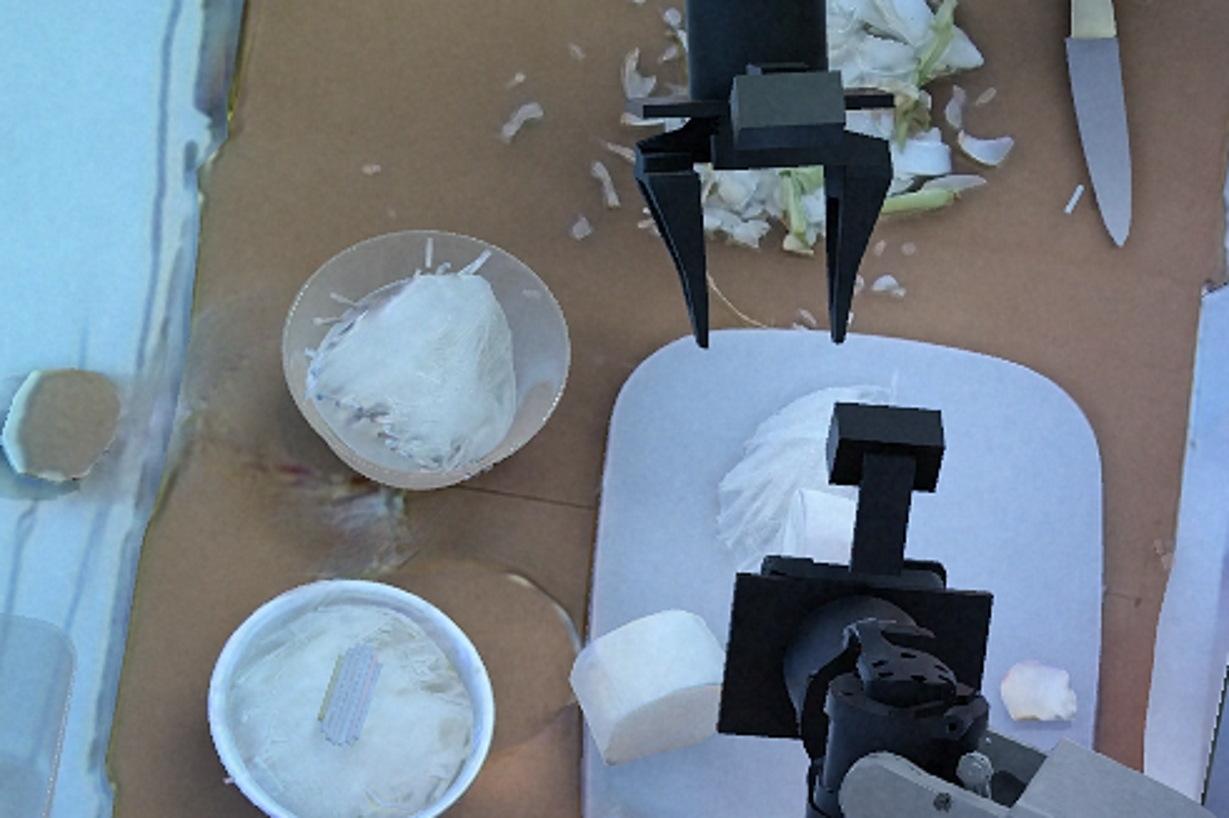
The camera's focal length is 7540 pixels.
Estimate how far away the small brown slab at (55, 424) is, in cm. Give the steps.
Actual size ≈ 4.6 cm
Edge pixels: (7, 412), (114, 439)
Size in pixels = √((114 - 7)² + (439 - 412)²) = 110 px
Depth = focal length · actual size / size in pixels = 7540 · 4.6 / 110 = 315.3 cm
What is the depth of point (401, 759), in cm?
303.9
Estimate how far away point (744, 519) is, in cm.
315.4
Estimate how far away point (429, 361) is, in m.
3.11
